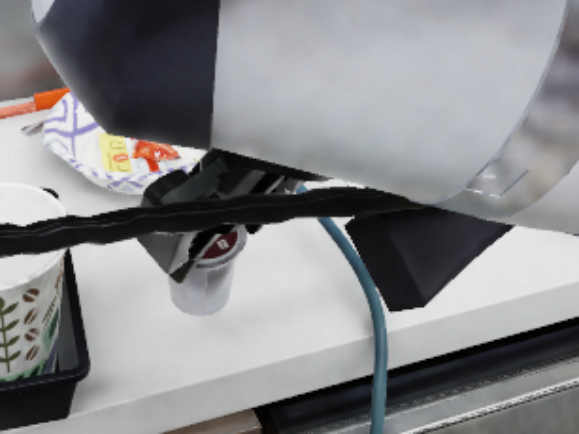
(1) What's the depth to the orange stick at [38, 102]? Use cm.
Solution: 78
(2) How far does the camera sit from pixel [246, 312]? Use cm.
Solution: 62
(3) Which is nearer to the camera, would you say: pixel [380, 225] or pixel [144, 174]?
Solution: pixel [380, 225]
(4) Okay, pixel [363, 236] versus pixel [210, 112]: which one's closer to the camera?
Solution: pixel [210, 112]
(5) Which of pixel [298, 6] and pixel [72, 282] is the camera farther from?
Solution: pixel [72, 282]
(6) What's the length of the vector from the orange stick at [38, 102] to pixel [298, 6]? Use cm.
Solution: 62
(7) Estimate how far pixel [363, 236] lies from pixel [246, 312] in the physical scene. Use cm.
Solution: 29
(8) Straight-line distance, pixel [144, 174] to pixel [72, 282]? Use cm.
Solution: 13
